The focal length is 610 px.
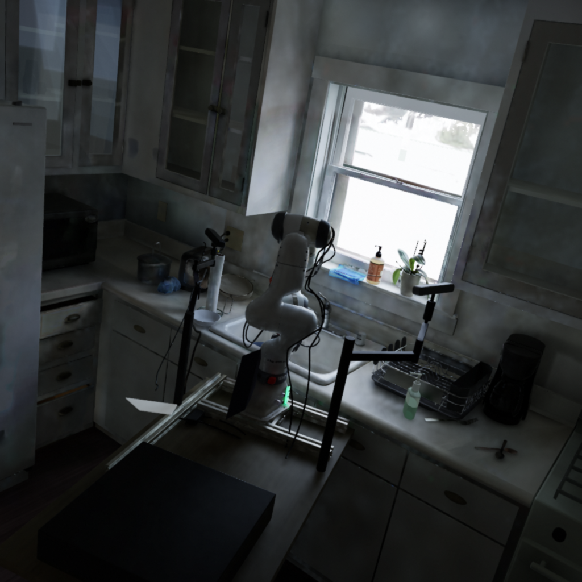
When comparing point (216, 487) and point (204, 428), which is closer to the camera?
point (216, 487)

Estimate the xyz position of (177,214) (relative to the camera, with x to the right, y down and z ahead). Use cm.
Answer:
(-65.7, -44.1, 351.8)

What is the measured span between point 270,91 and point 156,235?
1.31 metres

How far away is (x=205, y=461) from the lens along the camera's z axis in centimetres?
193.8

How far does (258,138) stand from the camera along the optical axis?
2686mm

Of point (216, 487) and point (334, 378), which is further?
point (334, 378)

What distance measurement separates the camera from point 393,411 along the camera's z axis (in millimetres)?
2282

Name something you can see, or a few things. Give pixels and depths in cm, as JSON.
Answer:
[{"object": "sash", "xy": [360, 175], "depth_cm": 286.7}, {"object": "dish rack", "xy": [461, 394], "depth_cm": 221.9}, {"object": "flat blue rectangle", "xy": [341, 273], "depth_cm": 289.4}]

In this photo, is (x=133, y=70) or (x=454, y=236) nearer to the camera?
(x=454, y=236)

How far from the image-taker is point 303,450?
2077 millimetres

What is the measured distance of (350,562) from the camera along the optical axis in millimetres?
2413

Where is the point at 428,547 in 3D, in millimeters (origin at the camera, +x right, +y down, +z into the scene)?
(494, 921, 2189)

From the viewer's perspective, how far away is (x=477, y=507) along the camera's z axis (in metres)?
2.05

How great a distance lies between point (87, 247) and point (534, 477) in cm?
230.7

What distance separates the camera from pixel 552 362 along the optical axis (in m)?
2.44

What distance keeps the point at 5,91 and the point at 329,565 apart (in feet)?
7.87

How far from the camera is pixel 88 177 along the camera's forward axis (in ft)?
11.39

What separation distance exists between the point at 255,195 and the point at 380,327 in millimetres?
845
